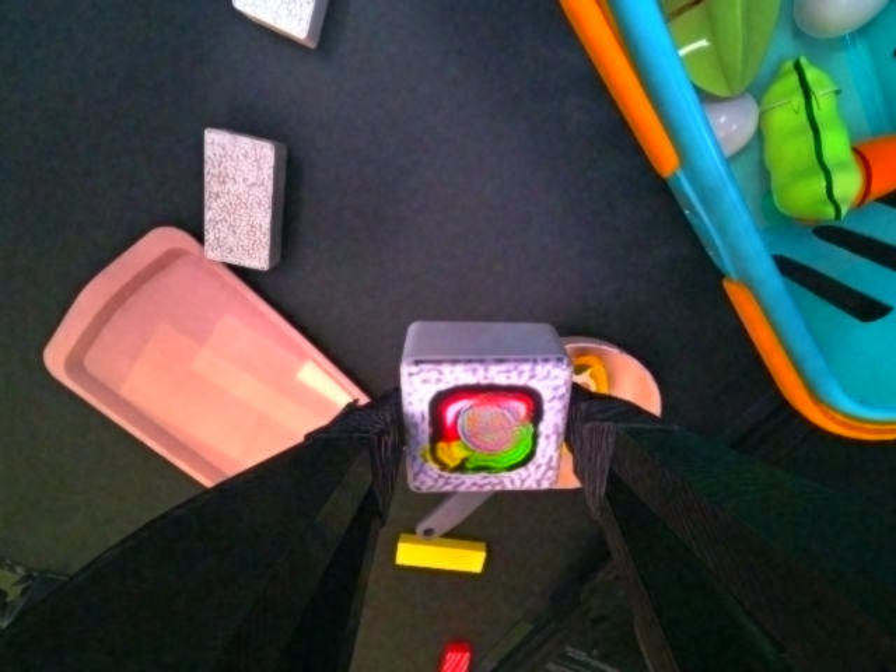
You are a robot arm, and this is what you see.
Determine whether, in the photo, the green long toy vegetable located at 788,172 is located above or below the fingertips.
Above

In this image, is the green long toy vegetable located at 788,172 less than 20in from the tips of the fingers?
Yes

